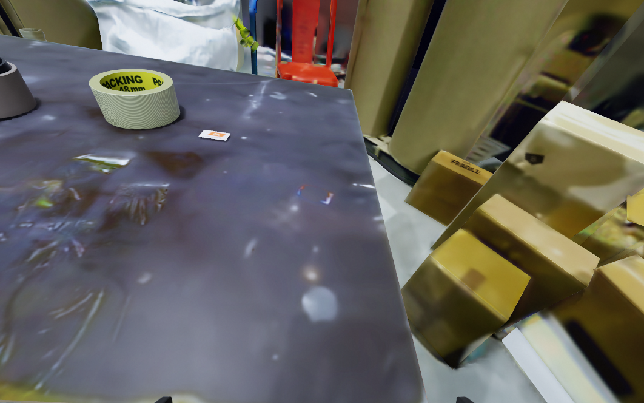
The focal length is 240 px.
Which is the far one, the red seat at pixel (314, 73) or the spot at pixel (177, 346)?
The red seat at pixel (314, 73).
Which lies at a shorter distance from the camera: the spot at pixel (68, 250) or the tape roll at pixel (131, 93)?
The spot at pixel (68, 250).
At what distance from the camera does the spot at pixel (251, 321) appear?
0.186 m.
